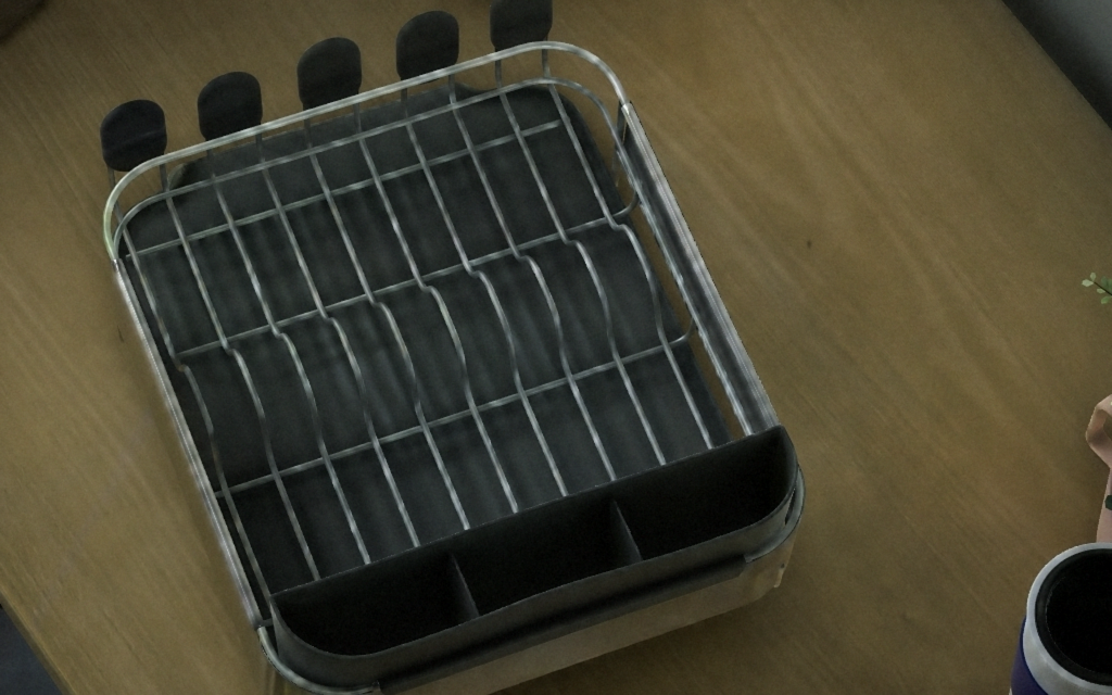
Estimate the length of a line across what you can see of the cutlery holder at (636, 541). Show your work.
True size ≈ 7.3 cm
Edges: (522, 510), (564, 635)
Size in the image = √((564 − 522)² + (635 − 510)²) = 132 px
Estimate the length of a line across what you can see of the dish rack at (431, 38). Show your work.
True size ≈ 34.1 cm
Edges: (160, 435), (688, 226)
Size in the image = √((688 − 160)² + (435 − 226)²) = 568 px
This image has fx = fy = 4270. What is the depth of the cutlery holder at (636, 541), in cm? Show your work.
Distance = focal length × true size ÷ size in the image = 4270 × 7.3 ÷ 132 = 236.1 cm
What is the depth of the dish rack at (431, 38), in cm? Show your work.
Distance = focal length × true size ÷ size in the image = 4270 × 34.1 ÷ 568 = 256.4 cm
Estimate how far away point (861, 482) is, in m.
2.529
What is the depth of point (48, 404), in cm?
252.2
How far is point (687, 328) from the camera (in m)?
2.570
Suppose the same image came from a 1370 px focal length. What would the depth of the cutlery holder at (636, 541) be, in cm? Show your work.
Distance = focal length × true size ÷ size in the image = 1370 × 7.3 ÷ 132 = 75.8 cm
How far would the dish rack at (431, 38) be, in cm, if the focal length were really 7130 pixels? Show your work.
Distance = focal length × true size ÷ size in the image = 7130 × 34.1 ÷ 568 = 428.1 cm
